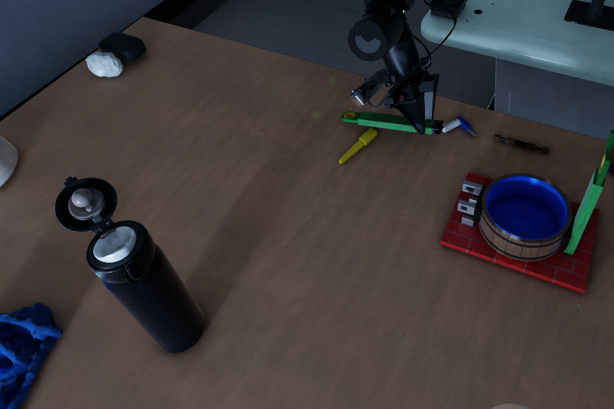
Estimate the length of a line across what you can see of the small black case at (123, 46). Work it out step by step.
Real size: about 9.6 cm
Endpoints: (104, 37), (142, 55)
Size in the image = sqrt((142 - 104)^2 + (55 - 37)^2) = 42 px
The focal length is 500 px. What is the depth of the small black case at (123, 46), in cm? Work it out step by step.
Distance = focal length * real size / size in the image = 500 * 9.6 / 42 = 114.3 cm
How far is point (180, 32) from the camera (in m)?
1.172
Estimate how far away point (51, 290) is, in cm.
72.1
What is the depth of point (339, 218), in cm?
77.0
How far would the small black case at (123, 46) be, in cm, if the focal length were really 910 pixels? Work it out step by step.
Distance = focal length * real size / size in the image = 910 * 9.6 / 42 = 208.0 cm
